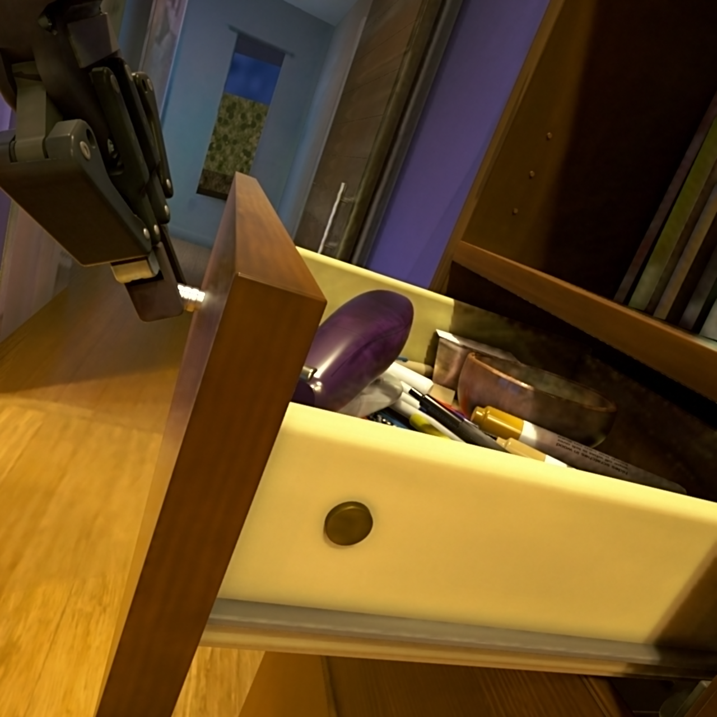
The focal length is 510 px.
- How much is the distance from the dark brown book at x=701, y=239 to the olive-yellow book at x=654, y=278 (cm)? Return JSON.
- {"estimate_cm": 4.5}
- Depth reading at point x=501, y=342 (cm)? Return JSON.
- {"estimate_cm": 46.7}
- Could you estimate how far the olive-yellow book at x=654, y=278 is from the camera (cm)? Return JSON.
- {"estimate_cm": 44.6}
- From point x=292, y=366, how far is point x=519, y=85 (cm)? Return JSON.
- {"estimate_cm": 42.1}
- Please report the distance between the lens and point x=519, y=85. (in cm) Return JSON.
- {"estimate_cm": 41.9}
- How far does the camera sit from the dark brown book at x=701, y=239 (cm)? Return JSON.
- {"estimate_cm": 42.7}
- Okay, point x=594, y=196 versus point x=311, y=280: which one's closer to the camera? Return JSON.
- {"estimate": "point x=311, y=280"}
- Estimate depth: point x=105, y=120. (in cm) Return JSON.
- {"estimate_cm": 19.1}
